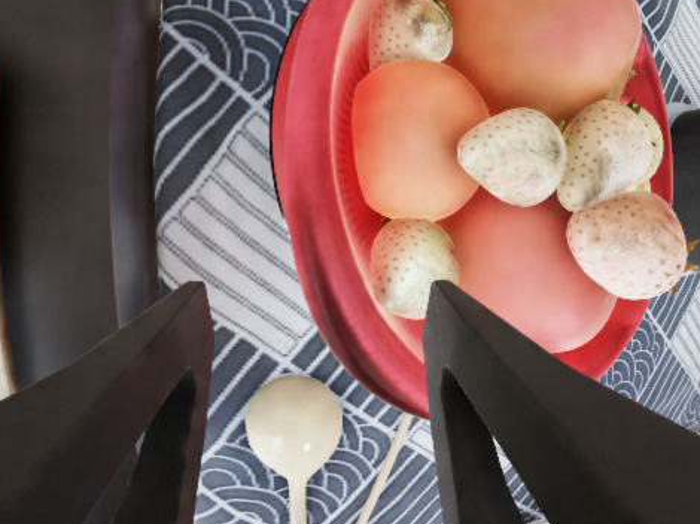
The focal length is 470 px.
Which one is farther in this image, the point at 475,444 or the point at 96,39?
the point at 96,39

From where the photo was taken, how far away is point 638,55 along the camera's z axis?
0.544 feet

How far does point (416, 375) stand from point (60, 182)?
10.5 centimetres

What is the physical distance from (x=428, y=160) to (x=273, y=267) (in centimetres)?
9.1

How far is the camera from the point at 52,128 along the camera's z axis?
10.0cm

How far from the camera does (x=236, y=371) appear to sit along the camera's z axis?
19.4cm

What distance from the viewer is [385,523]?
0.751 feet

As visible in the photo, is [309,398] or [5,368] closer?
[5,368]

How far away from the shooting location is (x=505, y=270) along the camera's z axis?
0.129m

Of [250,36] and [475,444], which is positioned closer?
[475,444]

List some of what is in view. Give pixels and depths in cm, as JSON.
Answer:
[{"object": "white strawberry", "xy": [398, 30], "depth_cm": 12.5}, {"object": "pink strawberry", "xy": [647, 246], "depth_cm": 10.6}, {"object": "cream spoon", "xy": [300, 447], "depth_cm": 18.7}, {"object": "tomato", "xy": [425, 170], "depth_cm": 12.2}, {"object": "large round fruit", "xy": [529, 34], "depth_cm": 11.0}]

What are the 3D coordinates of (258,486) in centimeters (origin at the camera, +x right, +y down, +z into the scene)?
(-4.1, 10.6, 20.0)

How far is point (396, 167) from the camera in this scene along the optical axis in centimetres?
12.3

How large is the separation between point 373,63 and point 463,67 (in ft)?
0.096

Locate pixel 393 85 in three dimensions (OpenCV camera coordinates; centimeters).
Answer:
(1.2, -4.8, 12.1)

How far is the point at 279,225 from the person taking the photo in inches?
7.46

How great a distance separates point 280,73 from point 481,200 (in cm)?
7.4

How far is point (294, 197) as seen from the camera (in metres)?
0.102
